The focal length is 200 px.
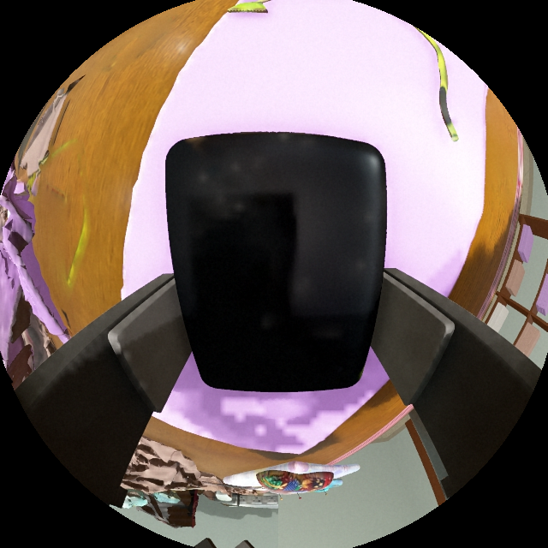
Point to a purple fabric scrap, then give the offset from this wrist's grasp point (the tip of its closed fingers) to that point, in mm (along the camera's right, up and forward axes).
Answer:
[60,332], offset (-174, -35, 18)

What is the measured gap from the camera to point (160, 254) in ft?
0.258

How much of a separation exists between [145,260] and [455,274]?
16.3 centimetres

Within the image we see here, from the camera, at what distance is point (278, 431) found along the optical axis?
125 millimetres

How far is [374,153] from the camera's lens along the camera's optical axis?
4.2 centimetres

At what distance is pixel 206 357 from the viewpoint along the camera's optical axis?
0.199ft

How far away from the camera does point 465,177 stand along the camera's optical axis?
60 mm

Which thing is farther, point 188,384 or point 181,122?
point 188,384

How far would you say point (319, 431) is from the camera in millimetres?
126

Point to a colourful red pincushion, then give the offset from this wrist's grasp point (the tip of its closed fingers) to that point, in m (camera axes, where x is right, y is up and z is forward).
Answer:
(284, 481), offset (0.009, -0.212, 0.060)

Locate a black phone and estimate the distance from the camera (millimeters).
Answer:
(300, 239), 50 millimeters

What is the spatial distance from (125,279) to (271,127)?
10.0cm

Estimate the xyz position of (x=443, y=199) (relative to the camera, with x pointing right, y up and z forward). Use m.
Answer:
(0.083, 0.036, 0.065)

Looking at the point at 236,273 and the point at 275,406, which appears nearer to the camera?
the point at 236,273

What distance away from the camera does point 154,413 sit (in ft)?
0.420

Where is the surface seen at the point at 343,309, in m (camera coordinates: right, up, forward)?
(0.021, -0.011, 0.055)

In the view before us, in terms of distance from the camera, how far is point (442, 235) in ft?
0.232

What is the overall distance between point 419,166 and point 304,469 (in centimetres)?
29.2

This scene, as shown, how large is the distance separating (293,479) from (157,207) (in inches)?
10.83
